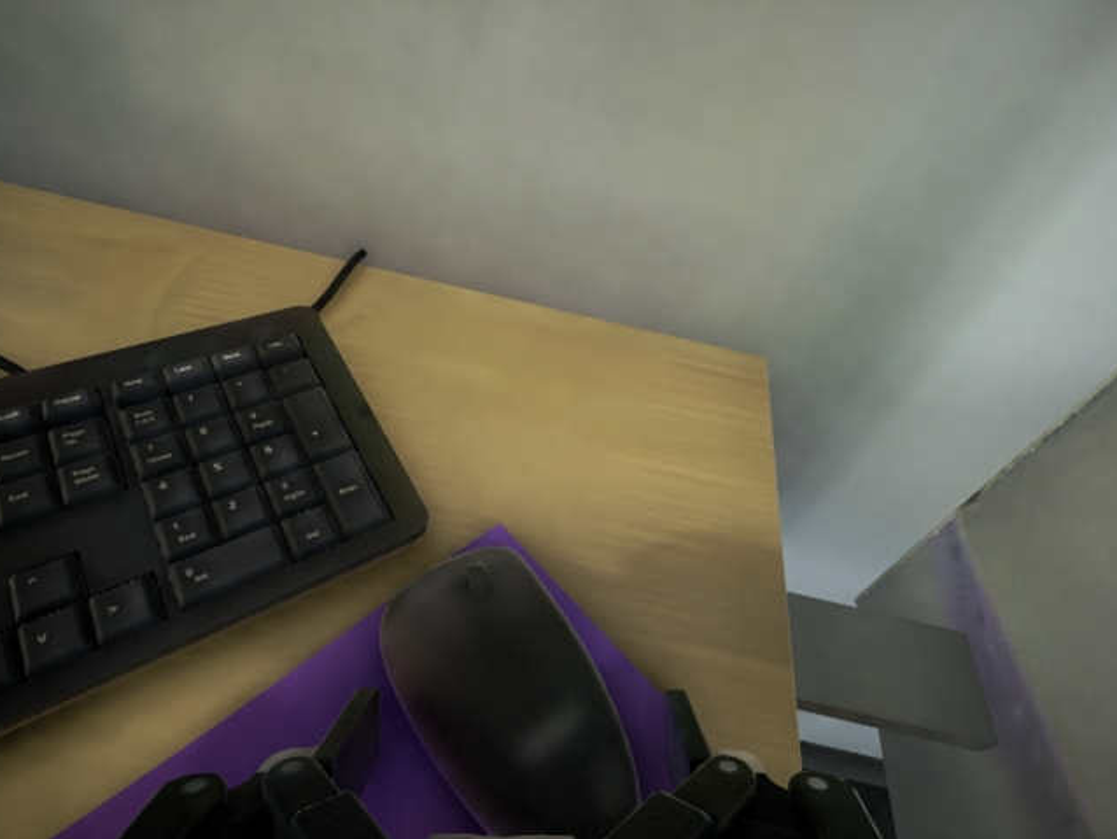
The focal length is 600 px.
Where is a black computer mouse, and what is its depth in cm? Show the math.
Position in the image: (496, 757)
Endpoints: (429, 756), (591, 659)
Apparent size = sqrt((591 - 429)^2 + (756 - 659)^2) = 189 px
True size: about 5.8 cm
Depth = focal length * true size / apparent size = 600 * 5.8 / 189 = 18.4 cm
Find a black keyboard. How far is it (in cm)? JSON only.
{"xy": [238, 440], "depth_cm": 24.6}
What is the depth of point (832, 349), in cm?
37.1
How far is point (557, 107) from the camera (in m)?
0.297
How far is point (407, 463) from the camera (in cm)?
28.0
